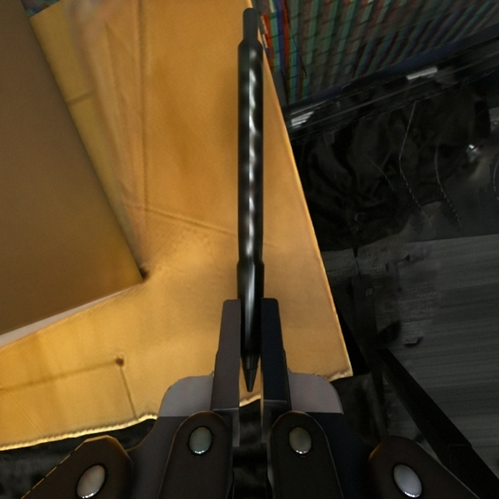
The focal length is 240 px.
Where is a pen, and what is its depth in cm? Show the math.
Location: (252, 280)
Opposite edges: (250, 7), (250, 392)
Apparent size = 392 - 7 = 385 px
Actual size: about 14.3 cm
Distance = focal length * actual size / apparent size = 240 * 14.3 / 385 = 8.9 cm
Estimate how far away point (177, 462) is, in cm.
4.5
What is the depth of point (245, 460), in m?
0.147
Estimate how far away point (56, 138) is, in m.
0.129
